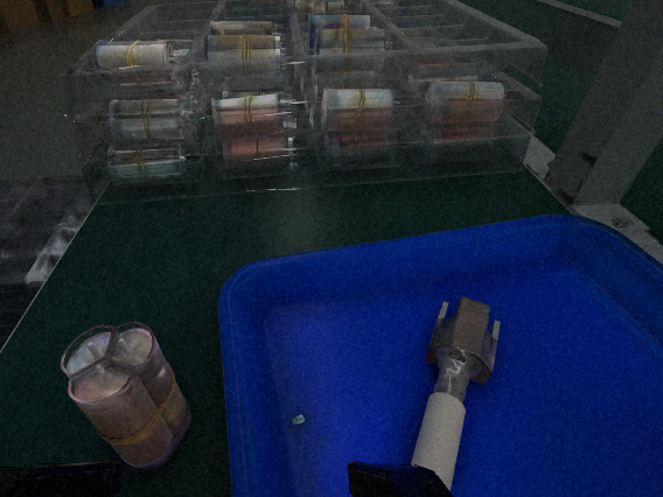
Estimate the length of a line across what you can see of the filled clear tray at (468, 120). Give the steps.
Actual size ≈ 39.0 cm
Edges: (77, 140), (537, 112)
Size in the image = sqrt((537 - 77)^2 + (140 - 112)^2) = 461 px
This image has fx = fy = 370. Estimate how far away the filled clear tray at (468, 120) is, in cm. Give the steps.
Depth = focal length * actual size / size in the image = 370 * 39.0 / 461 = 31.3 cm
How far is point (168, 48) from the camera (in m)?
0.317
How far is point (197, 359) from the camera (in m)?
0.209
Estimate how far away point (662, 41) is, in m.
0.224
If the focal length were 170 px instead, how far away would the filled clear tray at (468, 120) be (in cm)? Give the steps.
Depth = focal length * actual size / size in the image = 170 * 39.0 / 461 = 14.4 cm
